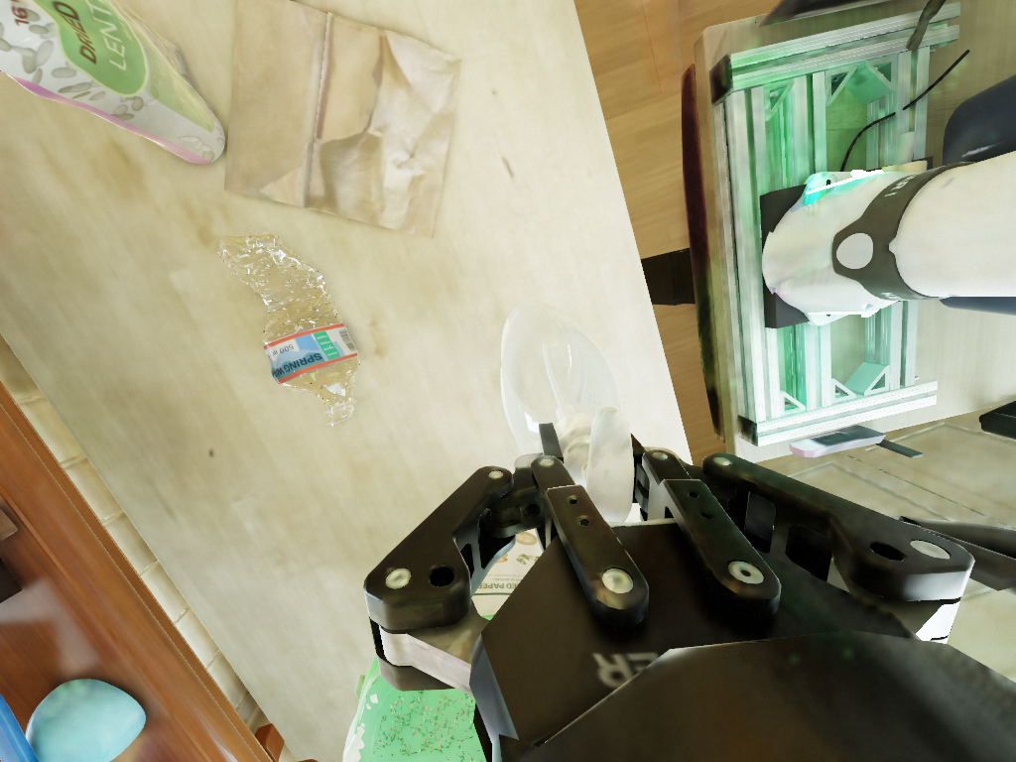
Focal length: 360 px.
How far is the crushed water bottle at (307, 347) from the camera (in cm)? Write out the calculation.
Actual span: about 18.3 cm
Opposite edges: (255, 234), (341, 420)
Span in the image = sqrt((341 - 255)^2 + (420 - 234)^2) = 205 px
Depth = focal length * actual span / span in the image = 360 * 18.3 / 205 = 32.1 cm
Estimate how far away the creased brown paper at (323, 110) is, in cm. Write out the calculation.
Actual span: about 20.2 cm
Opposite edges: (231, 89), (449, 140)
Span in the image = sqrt((449 - 231)^2 + (140 - 89)^2) = 224 px
Depth = focal length * actual span / span in the image = 360 * 20.2 / 224 = 32.5 cm
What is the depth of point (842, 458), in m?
1.227
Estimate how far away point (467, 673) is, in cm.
7.1
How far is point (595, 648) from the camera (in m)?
0.064
